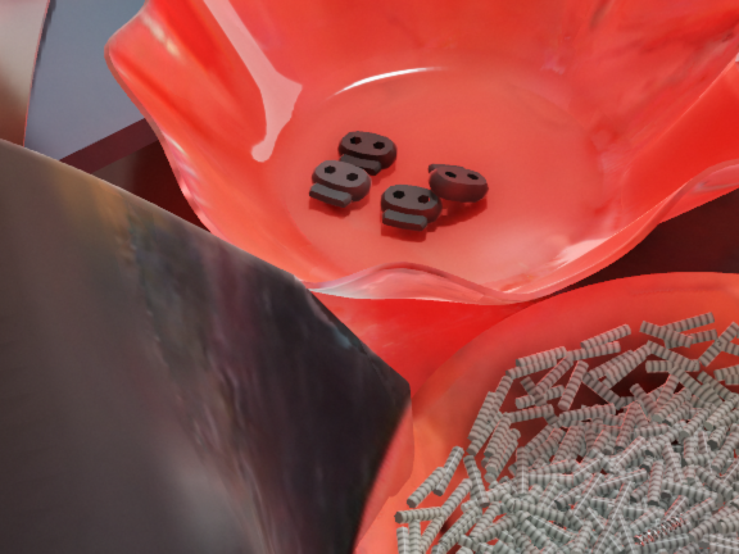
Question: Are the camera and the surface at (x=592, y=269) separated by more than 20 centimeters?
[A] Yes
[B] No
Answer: A

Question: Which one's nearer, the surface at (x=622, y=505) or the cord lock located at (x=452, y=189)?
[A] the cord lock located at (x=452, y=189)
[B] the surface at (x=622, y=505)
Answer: B

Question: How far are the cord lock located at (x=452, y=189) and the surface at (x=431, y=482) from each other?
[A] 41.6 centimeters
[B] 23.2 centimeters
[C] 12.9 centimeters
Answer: C

